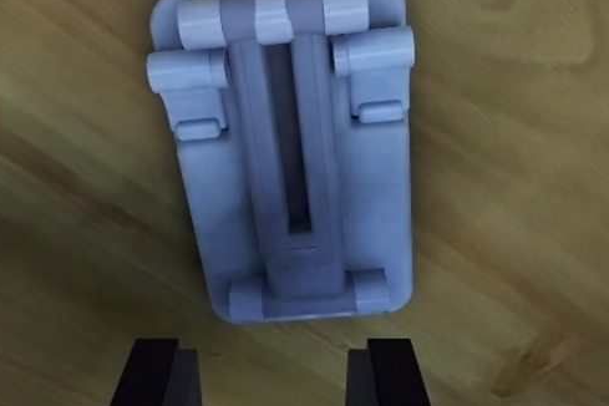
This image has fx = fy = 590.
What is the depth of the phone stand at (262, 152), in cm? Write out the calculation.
Real span ≈ 6.3 cm
Edge pixels: (179, 162), (409, 136)
Span in pixels = √((409 − 179)² + (162 − 136)²) = 231 px
Distance from the camera = focal length × real span / span in pixels = 590 × 6.3 / 231 = 16.1 cm
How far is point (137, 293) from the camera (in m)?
0.20
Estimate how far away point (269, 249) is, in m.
0.17
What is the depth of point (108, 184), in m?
0.18
